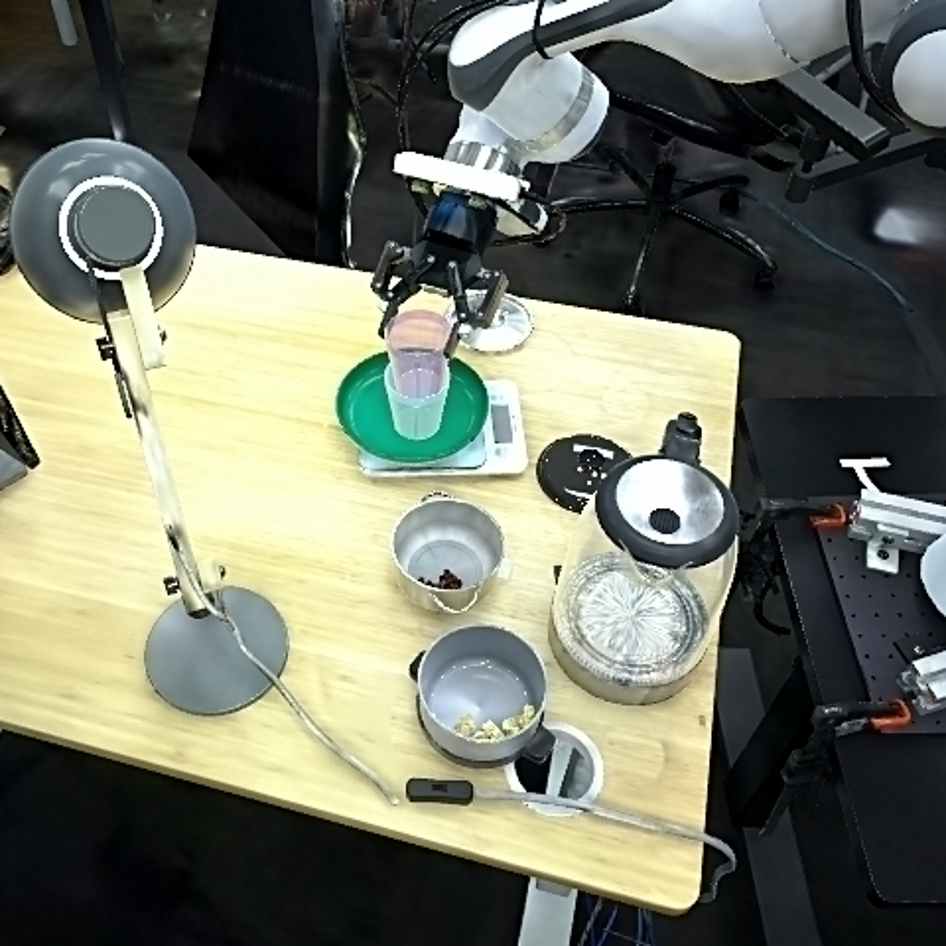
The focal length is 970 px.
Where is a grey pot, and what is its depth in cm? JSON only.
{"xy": [485, 663], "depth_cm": 99.7}
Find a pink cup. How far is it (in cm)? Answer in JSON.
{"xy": [405, 343], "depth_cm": 110.6}
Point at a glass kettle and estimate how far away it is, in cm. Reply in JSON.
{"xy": [655, 594], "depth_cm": 82.9}
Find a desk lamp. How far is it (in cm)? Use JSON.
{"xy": [95, 263], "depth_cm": 73.7}
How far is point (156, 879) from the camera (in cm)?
163.7
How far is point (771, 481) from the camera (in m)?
1.222
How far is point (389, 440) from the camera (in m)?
1.160
